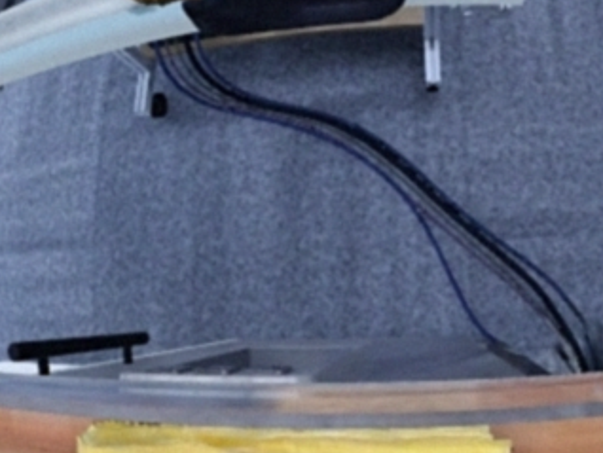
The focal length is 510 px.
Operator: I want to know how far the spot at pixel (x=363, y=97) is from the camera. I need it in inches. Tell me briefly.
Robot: Approximately 29.6 inches.
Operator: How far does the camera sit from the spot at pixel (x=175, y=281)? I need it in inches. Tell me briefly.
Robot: Maybe 30.7 inches.
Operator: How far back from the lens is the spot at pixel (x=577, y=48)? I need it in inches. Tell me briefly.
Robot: 27.0 inches from the camera.
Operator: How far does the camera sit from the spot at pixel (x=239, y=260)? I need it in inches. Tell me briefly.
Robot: It's 29.8 inches away.
